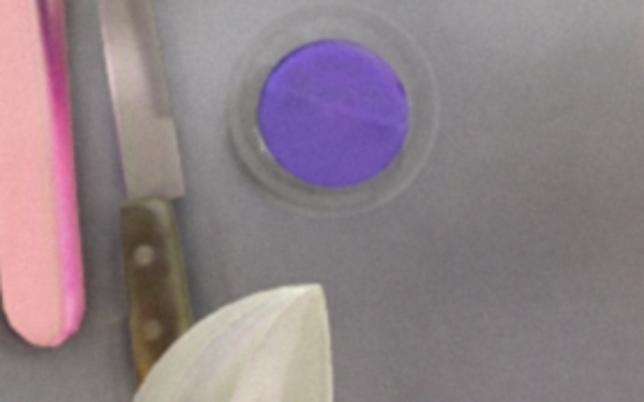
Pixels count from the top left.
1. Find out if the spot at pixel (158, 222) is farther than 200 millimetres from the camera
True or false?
true
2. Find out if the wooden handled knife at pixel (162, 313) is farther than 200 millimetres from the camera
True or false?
true
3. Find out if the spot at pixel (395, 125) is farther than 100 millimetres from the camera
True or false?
true
